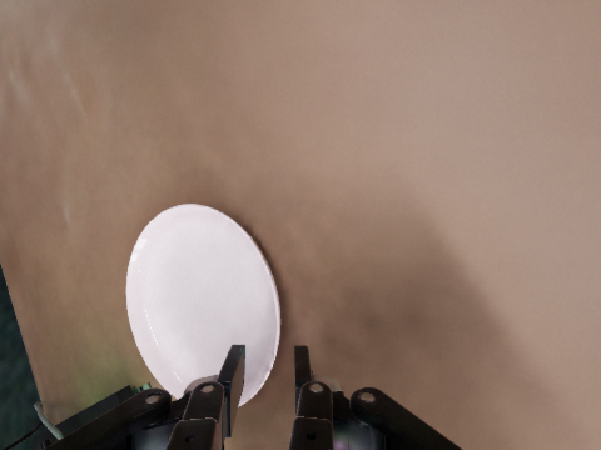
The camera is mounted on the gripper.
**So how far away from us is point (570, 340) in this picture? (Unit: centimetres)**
15.8

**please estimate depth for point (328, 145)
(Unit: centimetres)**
21.3

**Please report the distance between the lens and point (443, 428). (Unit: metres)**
0.186

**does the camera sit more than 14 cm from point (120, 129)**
Yes.

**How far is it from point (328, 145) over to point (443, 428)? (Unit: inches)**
8.1

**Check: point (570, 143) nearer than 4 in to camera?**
No.

